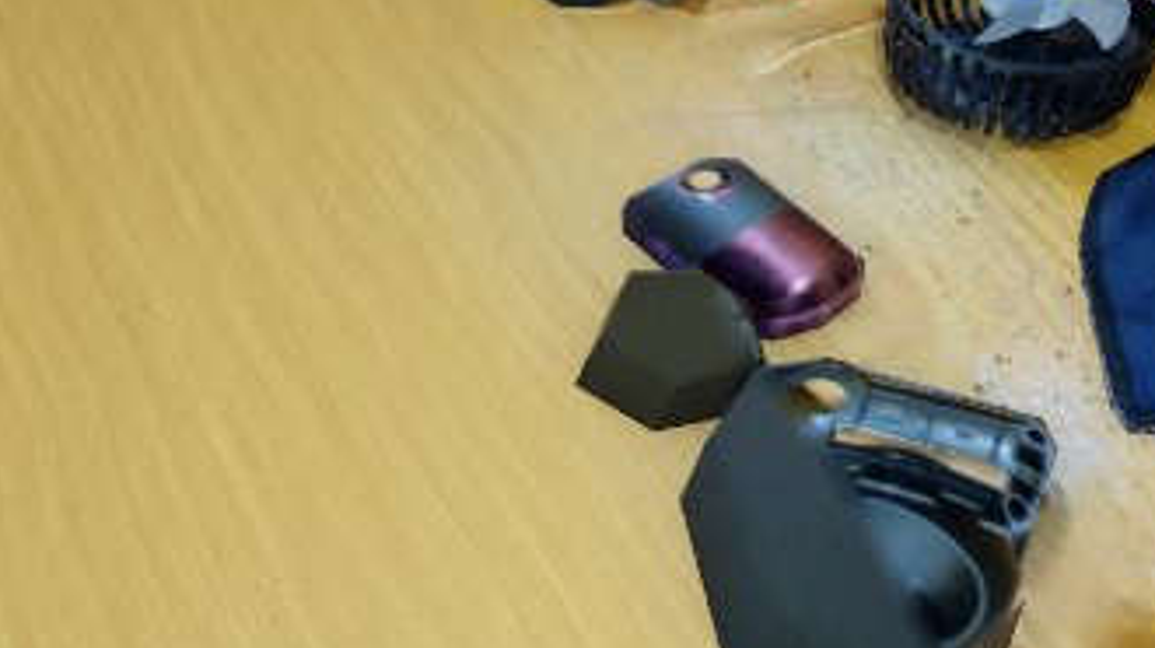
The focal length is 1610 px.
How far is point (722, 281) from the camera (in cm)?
40.4
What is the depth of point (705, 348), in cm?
37.9
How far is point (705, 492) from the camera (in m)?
0.359
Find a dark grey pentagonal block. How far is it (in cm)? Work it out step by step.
Pixel: (659, 341)
Edge pixels: (635, 419), (717, 283)
Span in the image = √((717 - 635)² + (419 - 283)²) = 159 px
Actual span ≈ 4.0 cm
Distance = focal length × actual span / span in the image = 1610 × 4.0 / 159 = 40.5 cm
